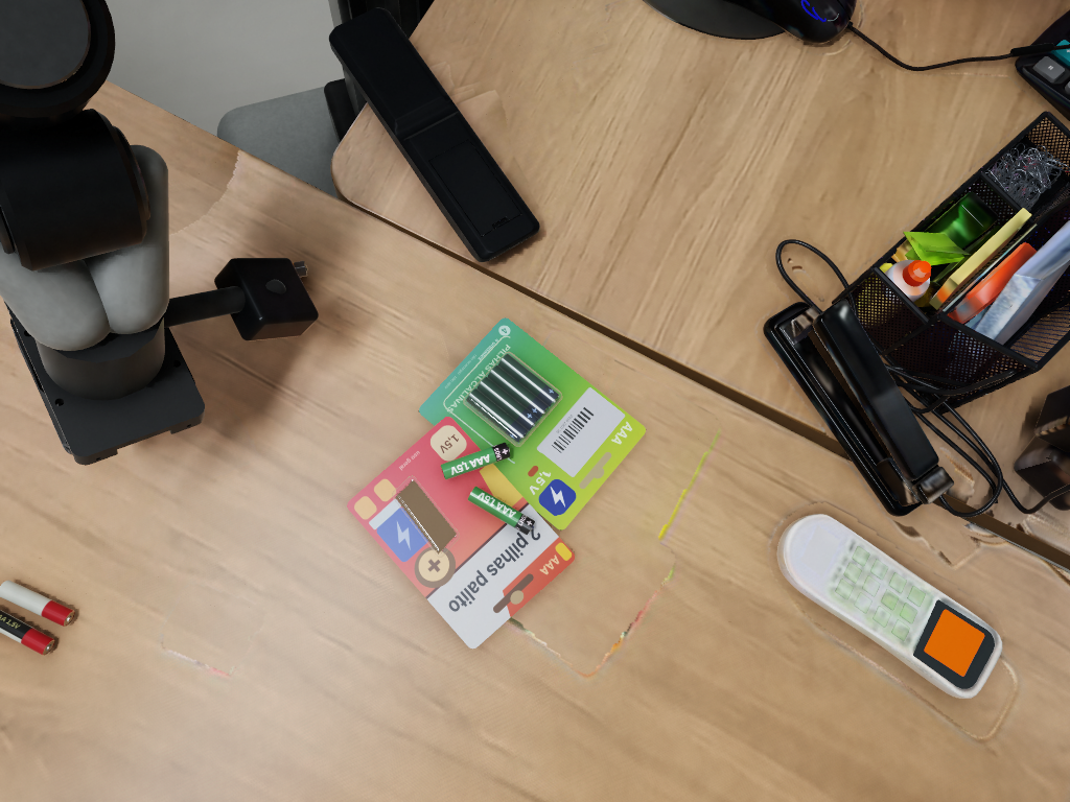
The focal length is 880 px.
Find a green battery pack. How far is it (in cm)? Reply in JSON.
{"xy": [534, 397], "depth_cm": 56.7}
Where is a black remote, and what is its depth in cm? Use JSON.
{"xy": [406, 81], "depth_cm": 61.2}
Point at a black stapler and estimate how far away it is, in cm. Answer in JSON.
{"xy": [855, 397], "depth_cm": 56.3}
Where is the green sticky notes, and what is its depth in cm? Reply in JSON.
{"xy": [934, 242], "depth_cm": 59.0}
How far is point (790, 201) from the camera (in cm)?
63.4
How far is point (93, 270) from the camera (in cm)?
38.8
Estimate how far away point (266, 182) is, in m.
0.605
